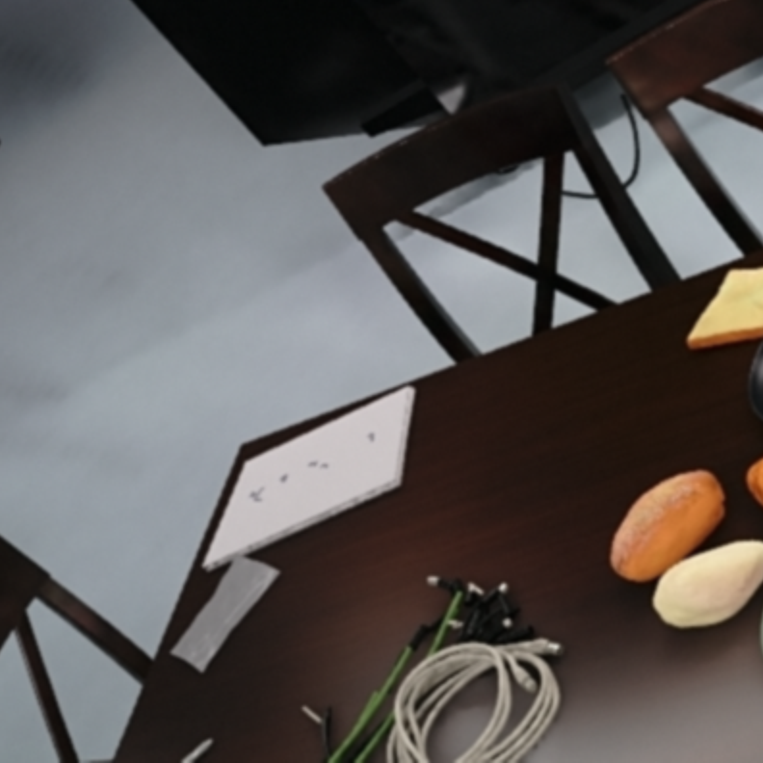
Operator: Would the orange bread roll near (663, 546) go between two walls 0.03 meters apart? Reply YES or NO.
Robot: NO
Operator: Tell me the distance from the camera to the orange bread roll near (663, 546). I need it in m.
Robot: 2.89 meters
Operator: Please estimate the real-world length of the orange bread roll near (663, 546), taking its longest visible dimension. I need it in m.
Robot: 0.14 meters
